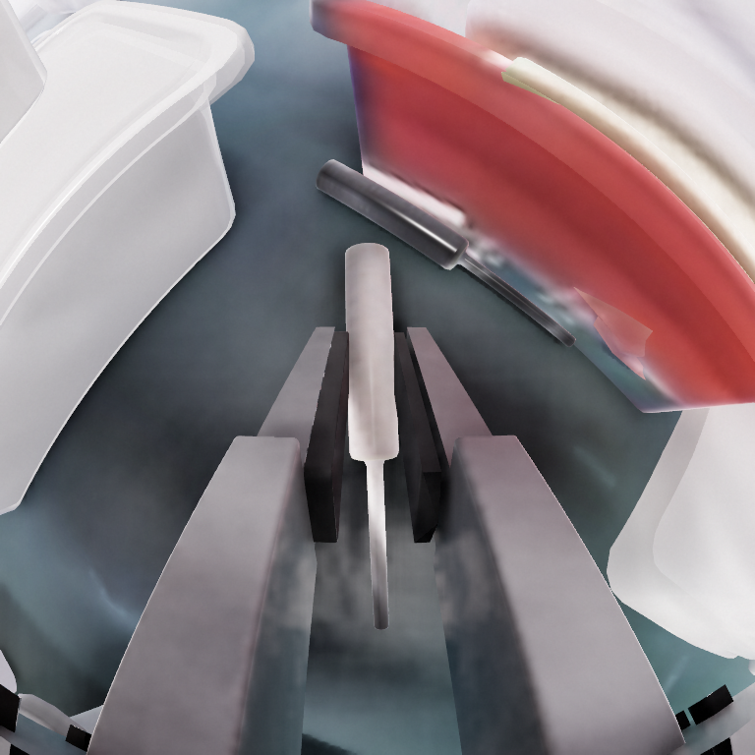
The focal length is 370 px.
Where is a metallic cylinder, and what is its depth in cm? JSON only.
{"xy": [367, 334], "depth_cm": 7.7}
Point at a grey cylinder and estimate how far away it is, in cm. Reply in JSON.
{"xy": [415, 221], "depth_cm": 9.4}
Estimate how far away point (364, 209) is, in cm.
9.8
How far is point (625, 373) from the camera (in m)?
0.09
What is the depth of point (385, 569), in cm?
7.3
